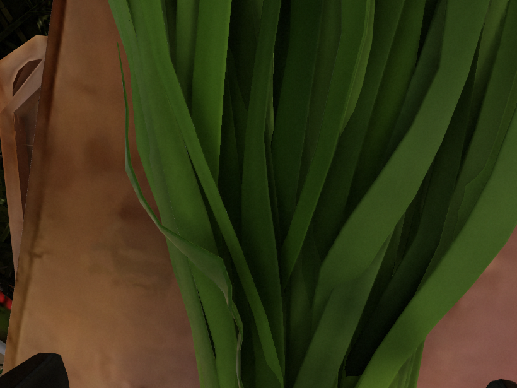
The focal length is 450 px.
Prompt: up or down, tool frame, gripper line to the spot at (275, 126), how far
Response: up by 45 millimetres

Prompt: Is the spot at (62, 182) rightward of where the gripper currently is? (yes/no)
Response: no

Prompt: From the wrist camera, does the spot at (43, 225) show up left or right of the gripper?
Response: left

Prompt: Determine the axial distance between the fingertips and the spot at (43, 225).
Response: approximately 87 millimetres

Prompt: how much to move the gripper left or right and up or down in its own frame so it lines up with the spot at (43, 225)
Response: left by 102 millimetres and down by 17 millimetres

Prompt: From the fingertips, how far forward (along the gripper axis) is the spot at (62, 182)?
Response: approximately 91 millimetres

